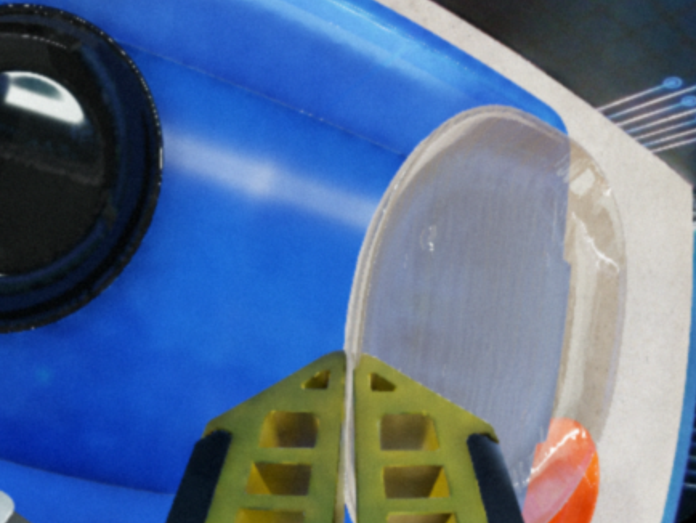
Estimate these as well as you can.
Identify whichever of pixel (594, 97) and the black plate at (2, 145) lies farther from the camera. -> pixel (594, 97)
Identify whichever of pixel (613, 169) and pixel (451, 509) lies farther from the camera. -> pixel (613, 169)
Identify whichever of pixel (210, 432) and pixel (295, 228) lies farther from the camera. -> pixel (295, 228)
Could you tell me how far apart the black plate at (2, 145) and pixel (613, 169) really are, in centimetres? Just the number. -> 48.2
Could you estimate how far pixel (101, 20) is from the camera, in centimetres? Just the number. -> 20.5
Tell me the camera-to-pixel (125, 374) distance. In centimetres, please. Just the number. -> 21.6
